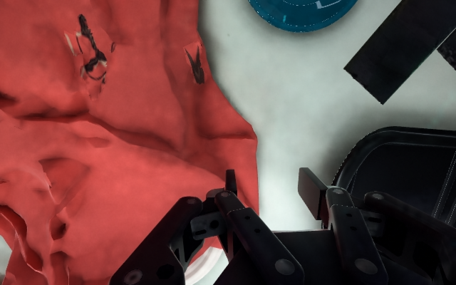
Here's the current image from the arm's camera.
Input: The gripper should point straight at pixel (x=400, y=78). How far must it move in each in-plane direction in centimeters? Just the number. Count right and up as positive.
Output: [11.9, 7.7]
Input: The gripper should point straight at pixel (x=372, y=0). How far must it move in each in-plane direction in centimeters? Just the number. Count right and up as positive.
Output: [8.5, 13.5]
Input: The gripper should point straight at pixel (x=396, y=28). How far must it move in each in-plane direction in centimeters? Just the number. Positive means right and up.
Output: [10.7, 11.5]
Input: Report the distance pixel (x=372, y=0) lies ahead of the fingertips along the gripper's heading. In centimeters, please. Just the number.
Output: 3.6
Input: If the end effector travels 8 centimeters straight along where it's pointed, does it stop short of pixel (x=400, y=78)? True or false?
Output: false
